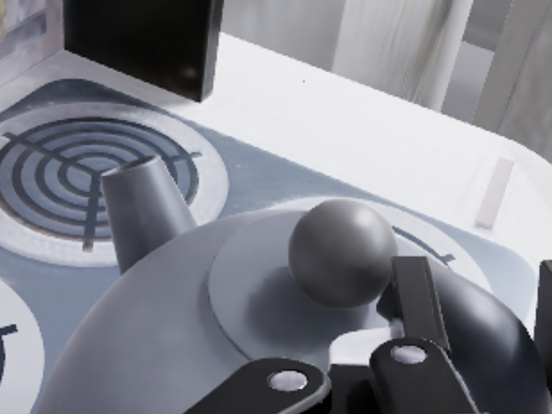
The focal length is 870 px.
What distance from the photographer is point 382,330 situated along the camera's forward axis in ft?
0.467

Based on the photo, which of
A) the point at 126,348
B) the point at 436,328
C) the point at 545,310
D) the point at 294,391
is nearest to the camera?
the point at 294,391

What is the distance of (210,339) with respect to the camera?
0.574 feet

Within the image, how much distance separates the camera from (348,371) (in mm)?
130

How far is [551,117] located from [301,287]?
0.629 m

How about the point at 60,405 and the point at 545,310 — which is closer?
the point at 545,310

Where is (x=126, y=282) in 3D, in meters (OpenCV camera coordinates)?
(-0.035, 0.017, 0.203)

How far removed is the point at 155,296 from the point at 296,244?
3.6 cm

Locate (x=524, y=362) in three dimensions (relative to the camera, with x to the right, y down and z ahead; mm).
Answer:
(45, 28, 155)

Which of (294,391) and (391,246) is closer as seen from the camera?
(294,391)

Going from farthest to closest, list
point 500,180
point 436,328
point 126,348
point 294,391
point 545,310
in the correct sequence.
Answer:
point 500,180
point 126,348
point 545,310
point 436,328
point 294,391

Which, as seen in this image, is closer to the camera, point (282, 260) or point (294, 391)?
point (294, 391)

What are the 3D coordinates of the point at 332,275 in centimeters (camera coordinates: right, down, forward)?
(1.1, 1.3, 16.8)

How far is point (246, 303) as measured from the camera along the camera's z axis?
178 mm

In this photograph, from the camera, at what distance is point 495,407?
0.504ft

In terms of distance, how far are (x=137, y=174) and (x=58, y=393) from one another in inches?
2.16

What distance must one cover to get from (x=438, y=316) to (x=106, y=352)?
0.257 feet

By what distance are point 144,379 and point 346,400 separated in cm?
6.4

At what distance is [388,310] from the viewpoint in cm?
16.2

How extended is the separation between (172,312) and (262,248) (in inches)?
0.96

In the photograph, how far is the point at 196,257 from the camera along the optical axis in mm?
195

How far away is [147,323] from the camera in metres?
0.183

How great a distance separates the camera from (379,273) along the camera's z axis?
0.170 metres
